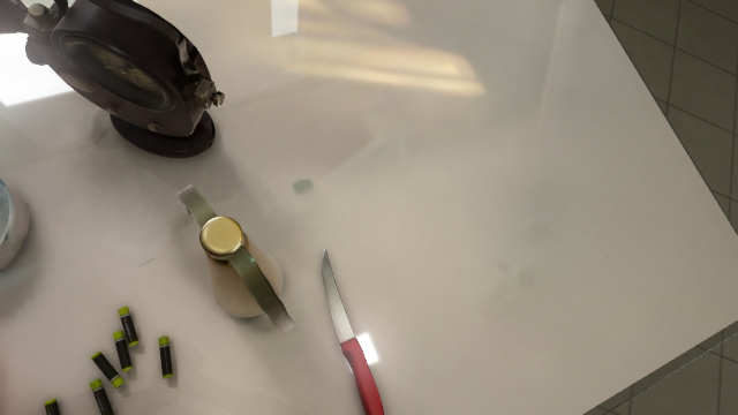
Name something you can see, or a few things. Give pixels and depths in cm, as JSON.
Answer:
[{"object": "red handled knife", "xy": [333, 296], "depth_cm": 52.0}, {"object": "gold cone fly fan", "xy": [224, 240], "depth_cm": 27.1}]

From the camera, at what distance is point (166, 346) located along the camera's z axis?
0.465 meters

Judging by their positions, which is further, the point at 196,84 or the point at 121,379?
the point at 121,379

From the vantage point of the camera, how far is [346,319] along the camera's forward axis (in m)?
0.514

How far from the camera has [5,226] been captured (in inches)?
17.35

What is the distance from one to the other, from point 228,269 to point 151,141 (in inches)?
11.92

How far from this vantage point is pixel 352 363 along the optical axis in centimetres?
49.7

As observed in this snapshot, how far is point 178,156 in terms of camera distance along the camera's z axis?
0.528 m

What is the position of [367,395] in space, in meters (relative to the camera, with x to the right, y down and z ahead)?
(-0.002, 0.216, 0.489)

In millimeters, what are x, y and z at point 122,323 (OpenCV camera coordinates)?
(-268, 126, 464)

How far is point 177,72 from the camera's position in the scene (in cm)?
38.4

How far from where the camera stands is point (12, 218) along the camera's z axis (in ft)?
1.467

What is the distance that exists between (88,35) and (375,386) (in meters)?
0.446

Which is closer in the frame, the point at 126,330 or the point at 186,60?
the point at 186,60

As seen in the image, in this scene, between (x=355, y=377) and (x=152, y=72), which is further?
(x=355, y=377)

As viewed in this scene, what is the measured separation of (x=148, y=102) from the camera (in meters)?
0.436

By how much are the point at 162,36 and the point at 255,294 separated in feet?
0.805

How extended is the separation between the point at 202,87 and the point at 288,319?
9.38 inches
